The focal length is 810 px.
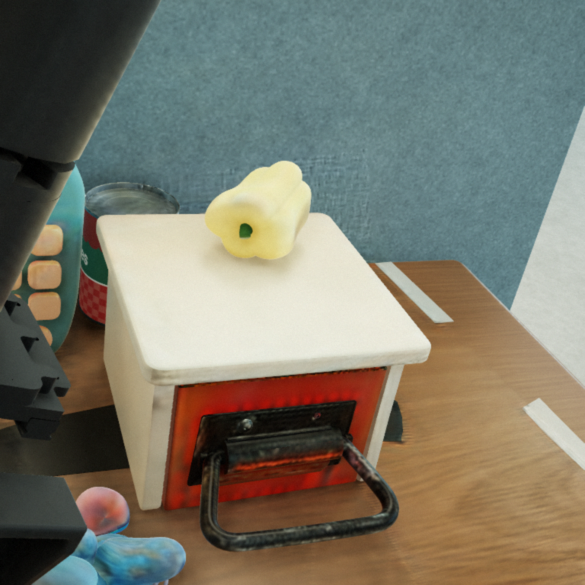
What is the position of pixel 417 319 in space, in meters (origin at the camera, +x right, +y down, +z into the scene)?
(0.097, 0.021, 0.631)

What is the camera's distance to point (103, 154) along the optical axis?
0.567m

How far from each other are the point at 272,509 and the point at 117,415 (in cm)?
10.9

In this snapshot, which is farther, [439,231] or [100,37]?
[439,231]

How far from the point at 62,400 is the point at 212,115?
0.745 ft

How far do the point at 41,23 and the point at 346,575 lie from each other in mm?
320

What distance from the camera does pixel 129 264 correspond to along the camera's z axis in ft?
1.424

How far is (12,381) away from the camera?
8.30 inches

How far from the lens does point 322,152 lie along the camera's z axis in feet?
2.060

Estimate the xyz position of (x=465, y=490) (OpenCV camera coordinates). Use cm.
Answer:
(10.1, 11.6, 47.6)

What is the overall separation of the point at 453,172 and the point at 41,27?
54.4cm

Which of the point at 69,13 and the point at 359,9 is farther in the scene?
the point at 359,9

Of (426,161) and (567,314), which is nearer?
(426,161)

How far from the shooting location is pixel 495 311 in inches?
26.05

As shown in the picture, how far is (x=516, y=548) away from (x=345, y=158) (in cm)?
32.2

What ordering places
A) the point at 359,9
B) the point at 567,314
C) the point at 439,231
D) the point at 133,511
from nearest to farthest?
1. the point at 133,511
2. the point at 359,9
3. the point at 439,231
4. the point at 567,314

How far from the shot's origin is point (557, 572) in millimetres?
435

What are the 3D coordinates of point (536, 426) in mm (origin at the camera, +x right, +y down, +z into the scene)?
(162, 89, 540)

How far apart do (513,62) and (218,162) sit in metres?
0.248

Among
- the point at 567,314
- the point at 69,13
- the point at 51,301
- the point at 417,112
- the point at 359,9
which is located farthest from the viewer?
the point at 567,314

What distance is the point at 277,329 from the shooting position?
1.329 feet

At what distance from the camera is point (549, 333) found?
1.954 meters

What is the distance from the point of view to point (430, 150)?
2.173ft
